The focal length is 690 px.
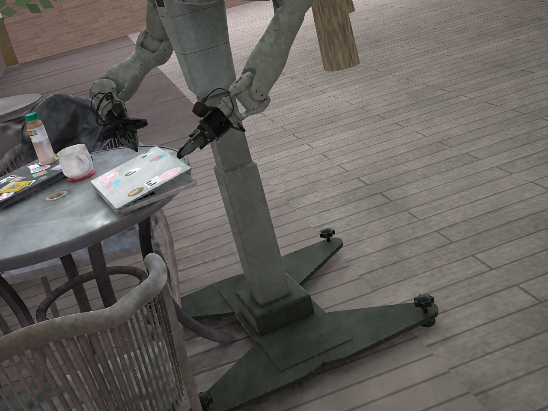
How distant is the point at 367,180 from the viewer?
3599mm

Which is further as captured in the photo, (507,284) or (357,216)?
(357,216)

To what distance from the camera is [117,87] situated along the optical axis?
226.9 cm

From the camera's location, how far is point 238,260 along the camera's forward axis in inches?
120.58

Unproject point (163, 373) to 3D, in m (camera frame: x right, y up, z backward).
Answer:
(-0.259, -0.392, -1.625)

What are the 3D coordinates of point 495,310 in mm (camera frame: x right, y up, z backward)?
(728, -343, -2276)

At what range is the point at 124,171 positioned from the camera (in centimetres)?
197.0

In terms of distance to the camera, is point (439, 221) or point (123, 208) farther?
point (439, 221)

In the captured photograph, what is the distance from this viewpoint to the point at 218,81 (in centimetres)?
206.7

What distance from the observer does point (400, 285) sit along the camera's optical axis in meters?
2.56

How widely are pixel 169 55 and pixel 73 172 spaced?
58.9 cm

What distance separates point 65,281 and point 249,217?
1418mm

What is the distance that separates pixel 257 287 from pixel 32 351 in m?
1.23

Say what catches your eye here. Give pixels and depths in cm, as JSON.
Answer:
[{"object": "chair", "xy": [138, 386], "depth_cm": 134.3}, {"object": "yellow sticker", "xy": [16, 187], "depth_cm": 212.9}, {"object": "silver laptop", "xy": [143, 185], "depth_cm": 181.6}, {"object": "white mug", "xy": [76, 165], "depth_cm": 211.2}]

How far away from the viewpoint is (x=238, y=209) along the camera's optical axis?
222.6 centimetres

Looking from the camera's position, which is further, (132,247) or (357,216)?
(357,216)

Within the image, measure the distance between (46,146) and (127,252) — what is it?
1.470 feet

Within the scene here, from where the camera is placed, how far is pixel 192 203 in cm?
387.9
